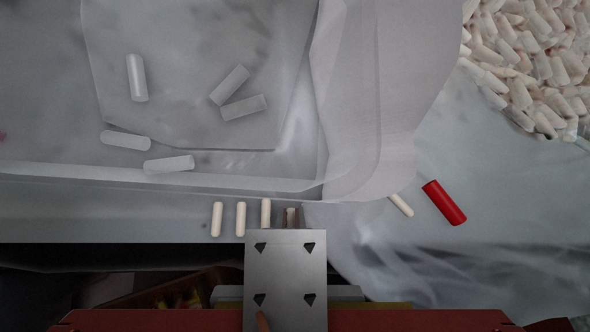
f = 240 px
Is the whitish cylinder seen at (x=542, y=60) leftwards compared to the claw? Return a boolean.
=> false
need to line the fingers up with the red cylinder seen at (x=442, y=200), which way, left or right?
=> right
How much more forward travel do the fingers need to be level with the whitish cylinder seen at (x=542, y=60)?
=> 97 millimeters
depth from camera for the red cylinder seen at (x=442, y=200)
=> 222 millimeters
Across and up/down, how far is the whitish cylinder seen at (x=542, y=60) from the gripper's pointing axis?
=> right: 267 millimeters, up: 133 millimeters
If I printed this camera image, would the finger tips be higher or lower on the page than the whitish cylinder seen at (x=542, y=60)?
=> lower
